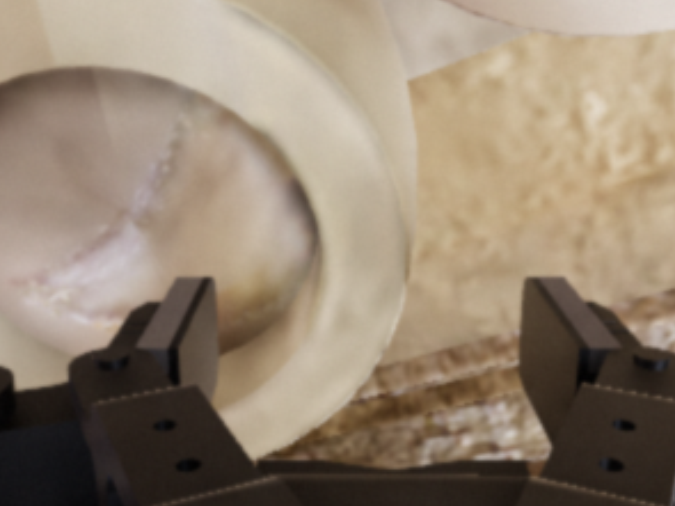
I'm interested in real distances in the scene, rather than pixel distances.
Input: What distance separates the spot at pixel (90, 195) from the spot at pixel (37, 319)?
Output: approximately 38 mm
Input: Could you estimate how far the spot at pixel (342, 280) is from the camera?
Output: approximately 183 mm
Input: The spot at pixel (278, 346) and the spot at pixel (3, 195): distance?
Output: approximately 71 mm
